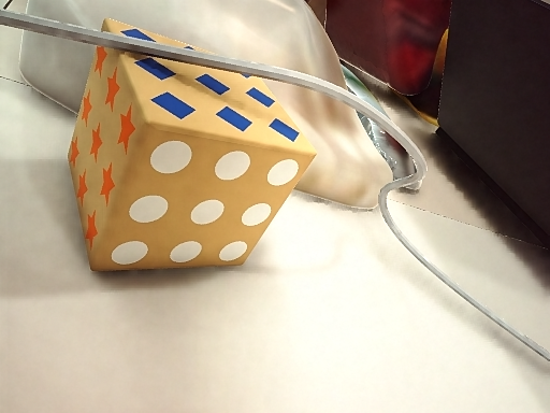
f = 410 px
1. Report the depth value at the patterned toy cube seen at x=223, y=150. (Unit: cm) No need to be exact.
12 cm
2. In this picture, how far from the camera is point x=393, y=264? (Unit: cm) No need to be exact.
23 cm
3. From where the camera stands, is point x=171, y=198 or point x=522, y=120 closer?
point x=171, y=198
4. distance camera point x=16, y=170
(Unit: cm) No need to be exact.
15 cm
